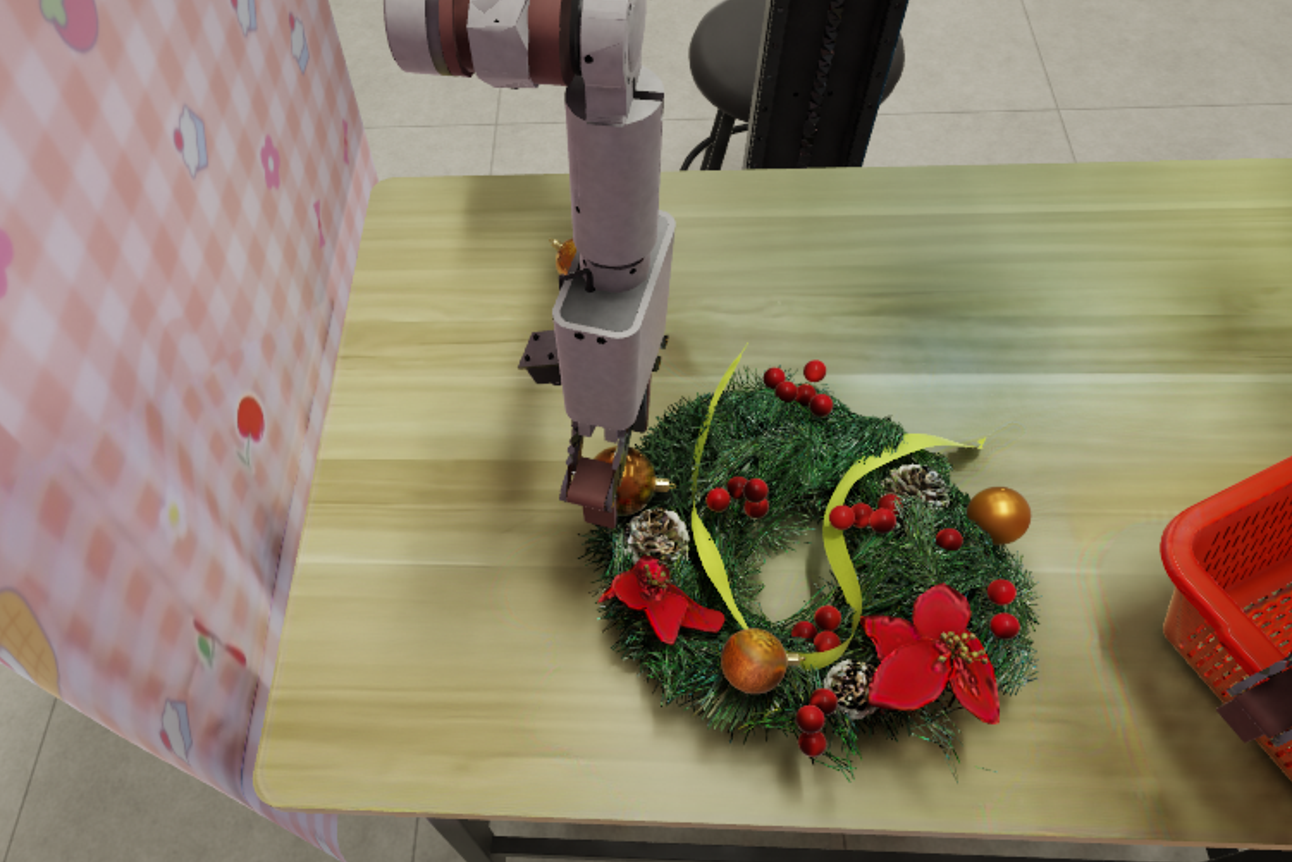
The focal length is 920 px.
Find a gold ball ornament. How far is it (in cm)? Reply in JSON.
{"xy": [750, 651], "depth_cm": 52.8}
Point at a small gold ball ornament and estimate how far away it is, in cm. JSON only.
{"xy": [1002, 513], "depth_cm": 59.2}
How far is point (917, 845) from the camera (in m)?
1.259
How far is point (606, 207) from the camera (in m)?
0.396
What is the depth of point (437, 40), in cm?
34.1
